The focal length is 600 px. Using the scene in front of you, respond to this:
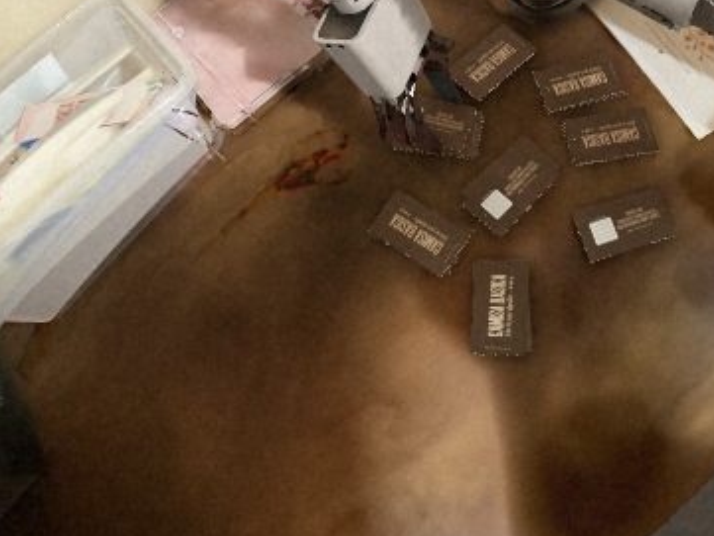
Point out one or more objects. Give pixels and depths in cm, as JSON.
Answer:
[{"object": "dark brown tag", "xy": [483, 70], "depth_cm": 59.6}]

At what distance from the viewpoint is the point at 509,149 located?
22.48 inches

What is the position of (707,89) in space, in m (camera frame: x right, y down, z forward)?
(0.356, -0.190, 0.532)

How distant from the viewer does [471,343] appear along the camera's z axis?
0.536 metres

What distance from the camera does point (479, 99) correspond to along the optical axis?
594mm

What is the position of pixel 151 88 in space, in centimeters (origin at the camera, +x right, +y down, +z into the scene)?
(-22.1, -18.9, 59.8)

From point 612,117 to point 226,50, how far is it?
435 millimetres

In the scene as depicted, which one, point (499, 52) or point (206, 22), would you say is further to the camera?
point (206, 22)

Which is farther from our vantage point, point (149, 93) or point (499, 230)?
point (149, 93)

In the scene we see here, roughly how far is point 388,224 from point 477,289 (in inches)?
4.26

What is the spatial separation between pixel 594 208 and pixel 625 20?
23.0 centimetres

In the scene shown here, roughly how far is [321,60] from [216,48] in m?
0.132

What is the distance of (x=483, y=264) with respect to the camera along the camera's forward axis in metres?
0.550

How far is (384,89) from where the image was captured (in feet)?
1.519

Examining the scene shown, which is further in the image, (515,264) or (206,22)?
(206,22)

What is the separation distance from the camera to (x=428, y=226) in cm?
57.3

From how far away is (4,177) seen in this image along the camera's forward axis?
0.595 metres

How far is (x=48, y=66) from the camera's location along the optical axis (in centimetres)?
62.5
